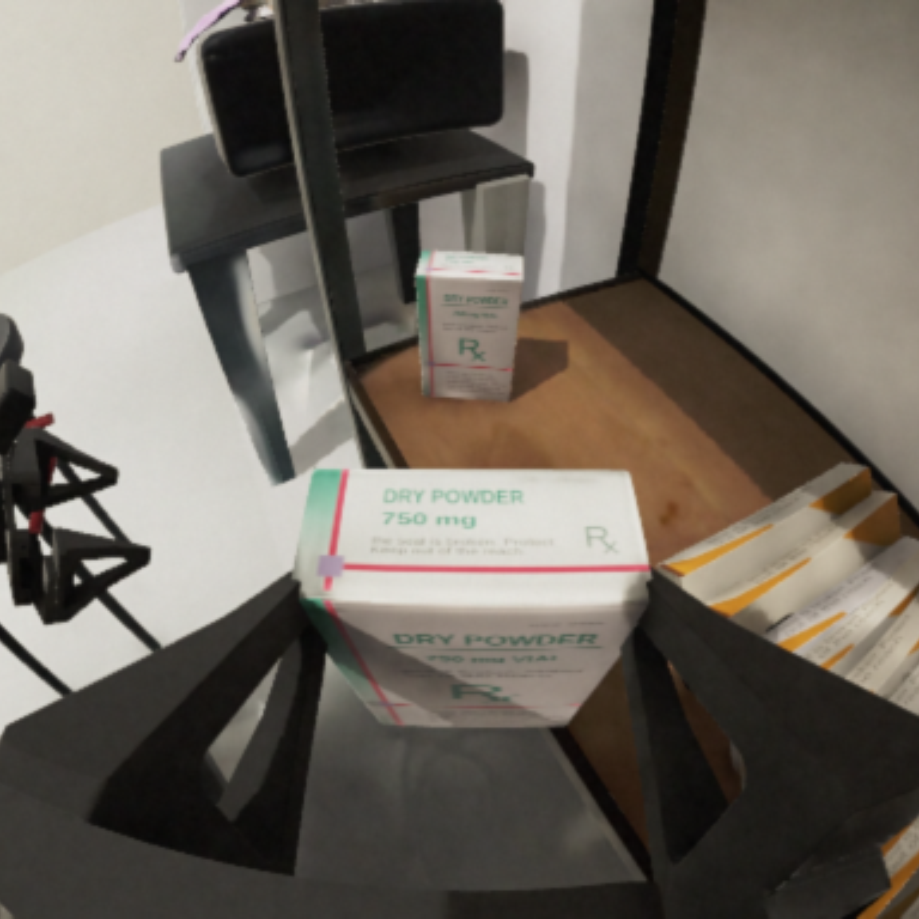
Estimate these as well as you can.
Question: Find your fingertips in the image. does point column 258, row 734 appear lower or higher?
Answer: Lower

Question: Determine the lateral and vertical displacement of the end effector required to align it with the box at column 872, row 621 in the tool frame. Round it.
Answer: Right 0.19 metres, down 0.08 metres

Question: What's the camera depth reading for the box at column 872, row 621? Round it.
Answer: ~0.20 metres

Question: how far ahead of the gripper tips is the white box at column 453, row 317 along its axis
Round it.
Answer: ~0.26 metres

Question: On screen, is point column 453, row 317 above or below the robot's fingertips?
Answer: Above

